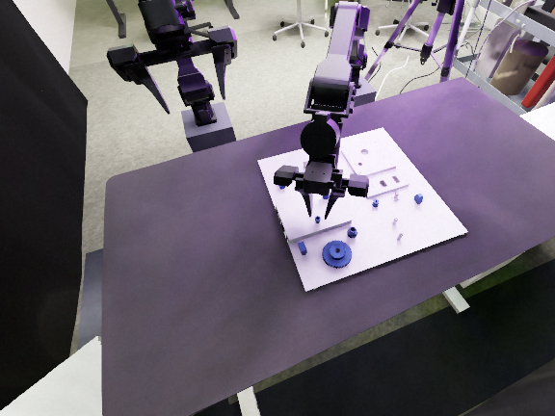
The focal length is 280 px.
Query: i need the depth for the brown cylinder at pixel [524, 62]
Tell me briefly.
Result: Roughly 1295 mm from the viewpoint.
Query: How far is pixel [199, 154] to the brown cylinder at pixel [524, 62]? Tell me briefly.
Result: Straight line: 1685 mm.
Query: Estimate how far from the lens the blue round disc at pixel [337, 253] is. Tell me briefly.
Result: I'd say 553 mm.
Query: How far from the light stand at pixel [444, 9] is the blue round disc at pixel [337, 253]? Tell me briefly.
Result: Looks like 957 mm.
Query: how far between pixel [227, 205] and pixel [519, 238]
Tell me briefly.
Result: About 668 mm apart.
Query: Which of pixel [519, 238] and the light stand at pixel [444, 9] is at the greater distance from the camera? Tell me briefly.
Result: The more distant is the light stand at pixel [444, 9].
